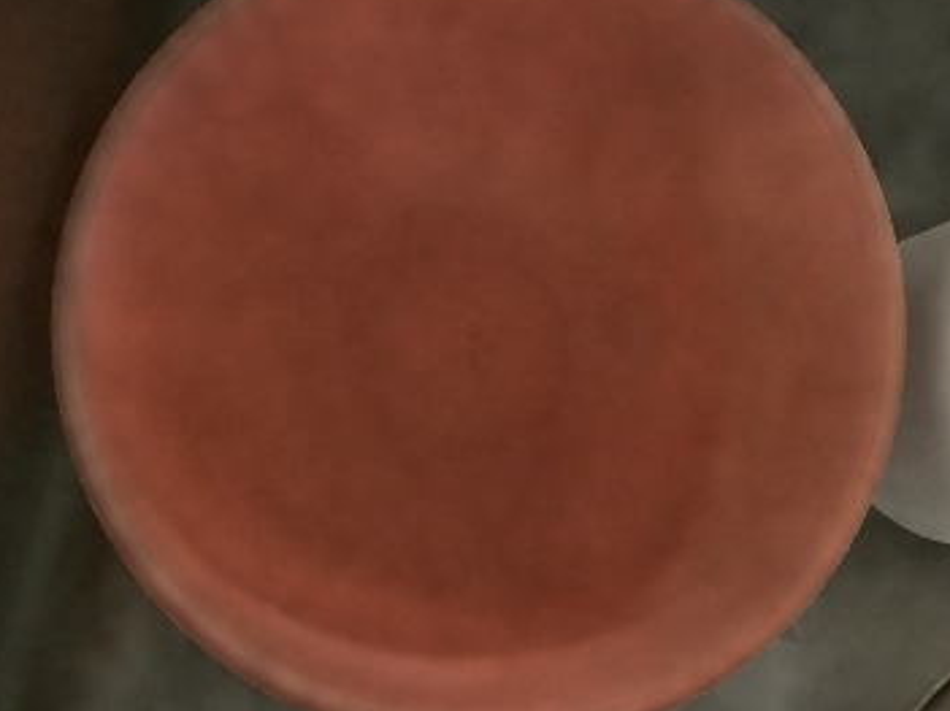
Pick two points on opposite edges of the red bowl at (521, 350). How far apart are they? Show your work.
Actual span ≈ 15.1 cm
Opposite edges: (52, 329), (906, 329)
Span in the image = 906 - 52 = 854 px
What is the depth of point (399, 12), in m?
0.231
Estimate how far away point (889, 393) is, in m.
0.210
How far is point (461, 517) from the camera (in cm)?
25.9
